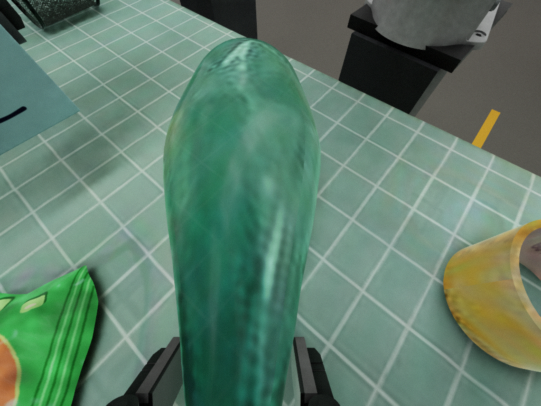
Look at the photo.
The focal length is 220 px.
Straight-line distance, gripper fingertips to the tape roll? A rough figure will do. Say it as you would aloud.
Sixteen centimetres
